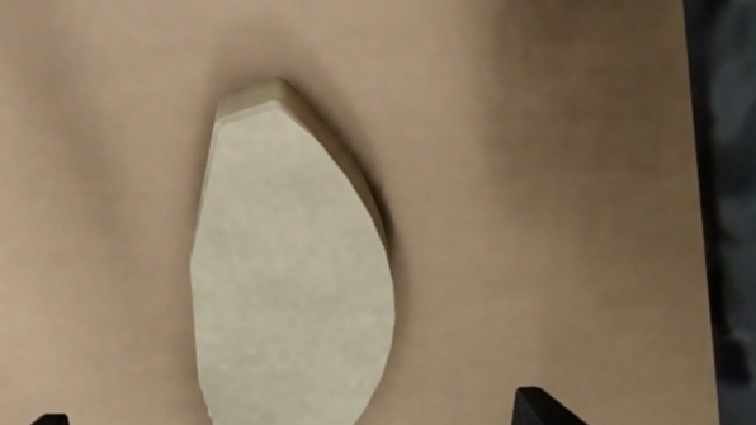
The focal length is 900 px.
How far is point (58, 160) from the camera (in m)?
0.137
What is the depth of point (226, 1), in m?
0.127
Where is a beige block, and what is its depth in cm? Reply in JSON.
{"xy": [329, 319], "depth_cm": 13.8}
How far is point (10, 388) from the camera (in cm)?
15.6
